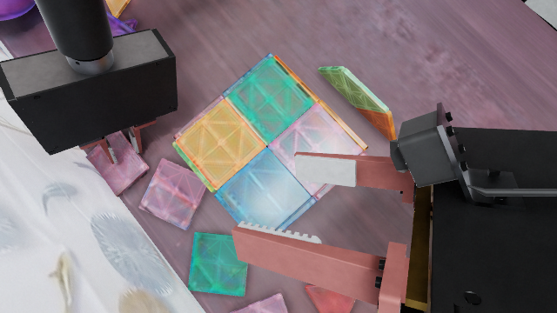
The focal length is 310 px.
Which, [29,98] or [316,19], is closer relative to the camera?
[29,98]

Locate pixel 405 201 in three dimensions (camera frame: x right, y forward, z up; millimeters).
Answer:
(78, 192, -28)

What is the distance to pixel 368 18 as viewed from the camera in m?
0.439

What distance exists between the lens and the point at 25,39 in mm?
472

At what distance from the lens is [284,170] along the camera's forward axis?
341 millimetres

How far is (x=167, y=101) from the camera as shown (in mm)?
353

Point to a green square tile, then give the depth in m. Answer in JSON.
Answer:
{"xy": [215, 262], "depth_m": 0.405}

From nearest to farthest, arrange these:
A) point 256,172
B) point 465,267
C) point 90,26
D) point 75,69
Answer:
point 465,267, point 90,26, point 75,69, point 256,172

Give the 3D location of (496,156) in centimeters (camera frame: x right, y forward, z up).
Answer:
(10.7, 15.3, 0.0)

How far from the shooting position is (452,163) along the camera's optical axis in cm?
11.8

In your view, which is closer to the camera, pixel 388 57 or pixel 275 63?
pixel 275 63

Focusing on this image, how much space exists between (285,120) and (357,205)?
6.11 inches

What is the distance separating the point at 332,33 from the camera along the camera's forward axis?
1.444 ft

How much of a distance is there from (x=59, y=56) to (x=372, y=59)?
36.3 cm

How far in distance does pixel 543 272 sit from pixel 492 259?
13 millimetres

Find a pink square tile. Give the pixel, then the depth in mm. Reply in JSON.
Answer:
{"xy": [164, 200], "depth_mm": 420}

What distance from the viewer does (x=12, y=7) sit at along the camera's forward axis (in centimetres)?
41.8

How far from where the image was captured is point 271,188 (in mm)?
340

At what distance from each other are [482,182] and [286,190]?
222 millimetres
